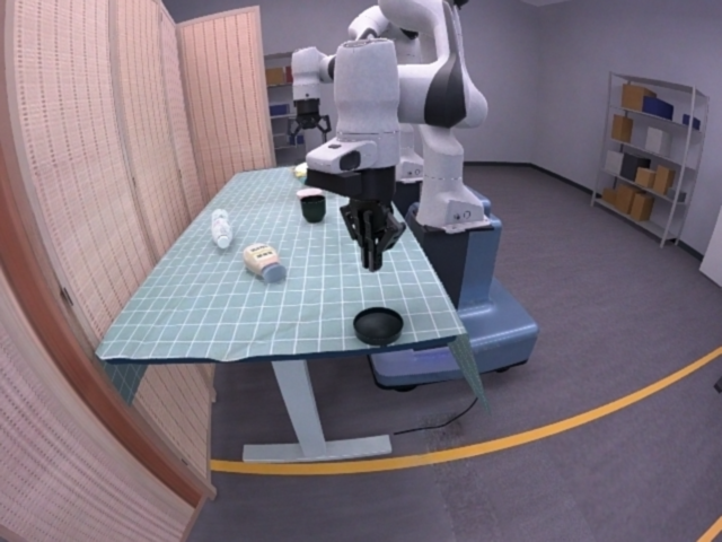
Query: Give me the depth of the clear water bottle seen at [219, 227].
Result: 79.6 cm
Query: What distance separates the beige sauce bottle seen at [258, 260] from the camera?
Result: 67.2 cm
Query: Check if the surface at [194, 171] is closer to camera than the black round container seen at [315, 203]. True or false?
Result: false
Query: If I'm looking through this camera, how far away is the black round dice tray seen at [373, 320]?
Result: 54.5 cm
Query: Can you tell me which is farther away, the surface at [107, 149] or the surface at [240, 102]?
Result: the surface at [240, 102]
Query: If I'm looking through this camera, how far away is the surface at [269, 190]?
Result: 126.6 cm
Query: Need depth of the surface at [378, 141] from the camera.
Result: 38.2 cm
